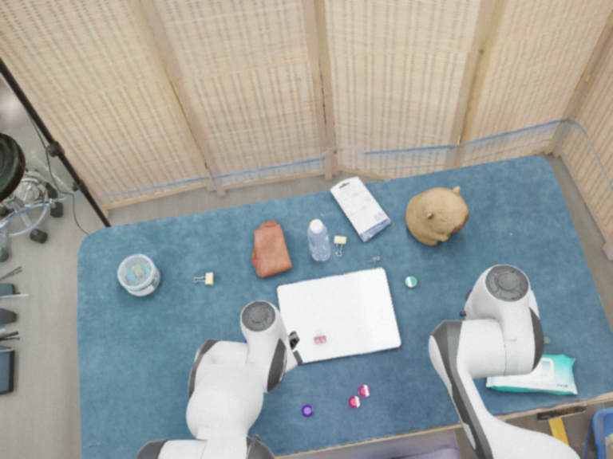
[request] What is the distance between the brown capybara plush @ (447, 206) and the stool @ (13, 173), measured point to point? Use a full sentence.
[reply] The brown capybara plush @ (447, 206) and the stool @ (13, 173) are 1.63 m apart.
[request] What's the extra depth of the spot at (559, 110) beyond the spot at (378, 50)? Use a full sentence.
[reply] Subtracting the depth of the spot at (378, 50) from that of the spot at (559, 110) gives 0.44 m.
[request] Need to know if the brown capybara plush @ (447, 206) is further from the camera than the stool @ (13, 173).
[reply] Nope.
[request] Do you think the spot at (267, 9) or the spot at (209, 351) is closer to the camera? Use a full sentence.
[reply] In the comparison between the spot at (267, 9) and the spot at (209, 351), the closer to the camera is the spot at (209, 351).
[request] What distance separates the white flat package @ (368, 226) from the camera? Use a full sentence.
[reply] The white flat package @ (368, 226) sits 1.82 m from the camera.
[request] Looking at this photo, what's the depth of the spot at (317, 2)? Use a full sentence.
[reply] The camera depth at the spot at (317, 2) is 1.90 m.
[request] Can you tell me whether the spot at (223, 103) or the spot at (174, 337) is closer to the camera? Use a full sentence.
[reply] Checking the spot at (223, 103) against the spot at (174, 337), the one with less depth is the spot at (174, 337).
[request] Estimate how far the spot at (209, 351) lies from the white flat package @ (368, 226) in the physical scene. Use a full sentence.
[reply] The segment joining the white flat package @ (368, 226) and the spot at (209, 351) has a length of 0.68 m.
